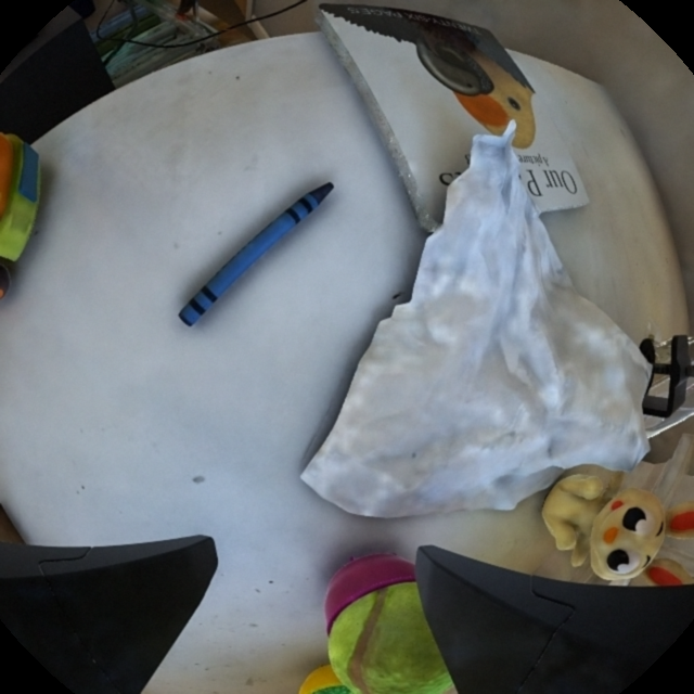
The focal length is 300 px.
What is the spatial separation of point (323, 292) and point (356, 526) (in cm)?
11.3

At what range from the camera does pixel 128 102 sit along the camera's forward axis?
0.096 meters

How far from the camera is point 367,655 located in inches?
2.66

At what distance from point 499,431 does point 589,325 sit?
8.5cm

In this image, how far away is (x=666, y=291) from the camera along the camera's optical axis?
0.236 meters

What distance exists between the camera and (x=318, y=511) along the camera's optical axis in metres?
0.128

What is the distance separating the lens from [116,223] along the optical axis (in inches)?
4.00

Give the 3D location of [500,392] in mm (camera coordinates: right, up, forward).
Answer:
(71, -21, 127)

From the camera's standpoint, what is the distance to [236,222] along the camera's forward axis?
0.116 meters

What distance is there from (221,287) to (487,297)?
111 mm

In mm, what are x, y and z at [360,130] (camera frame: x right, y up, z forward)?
(7, 111, 129)

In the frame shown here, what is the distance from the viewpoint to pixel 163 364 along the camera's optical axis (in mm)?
110

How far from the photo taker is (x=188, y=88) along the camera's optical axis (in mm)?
105

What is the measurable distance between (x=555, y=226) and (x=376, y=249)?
0.141 metres

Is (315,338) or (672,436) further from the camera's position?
(672,436)

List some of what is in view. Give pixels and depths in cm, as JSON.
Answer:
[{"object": "crumpled white sheet", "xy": [556, 397], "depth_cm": 12.7}, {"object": "blue crayon", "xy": [221, 281], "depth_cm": 10.8}, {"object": "magenta cup", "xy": [383, 570], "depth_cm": 10.9}]

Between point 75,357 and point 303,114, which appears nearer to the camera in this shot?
point 75,357
